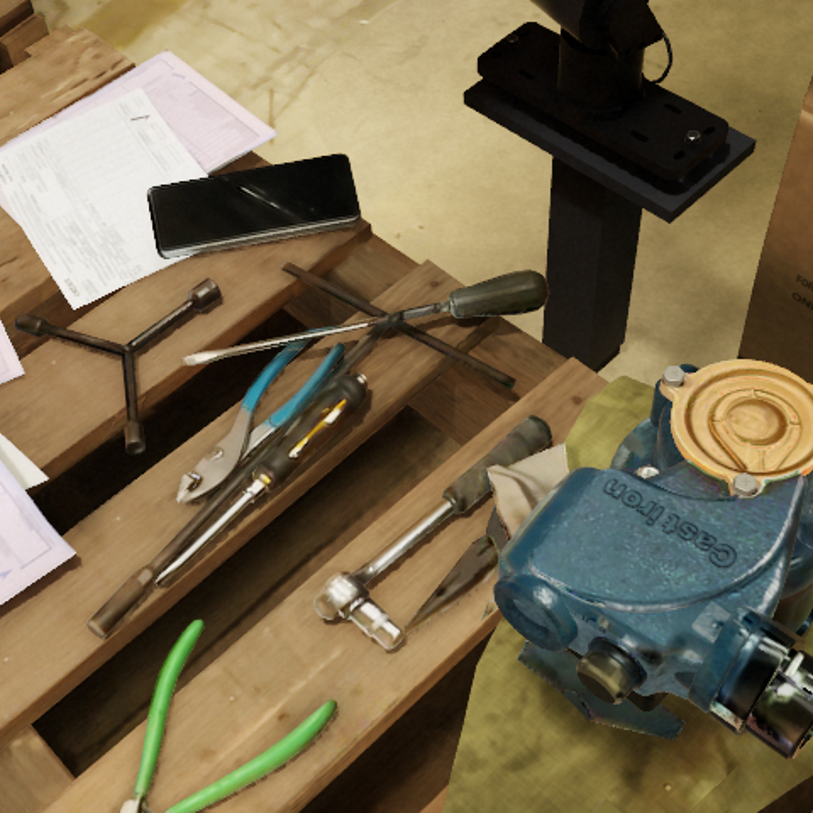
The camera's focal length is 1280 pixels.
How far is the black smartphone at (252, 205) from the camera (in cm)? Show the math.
Real span ≈ 16.2 cm
Edges: (152, 224), (355, 187)
Apparent span = √((355 - 152)² + (224 - 187)²) = 206 px
Depth = focal length × real span / apparent span = 1280 × 16.2 / 206 = 100.7 cm
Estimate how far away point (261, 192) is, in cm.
101.7
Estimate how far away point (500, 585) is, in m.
0.591
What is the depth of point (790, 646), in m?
0.531
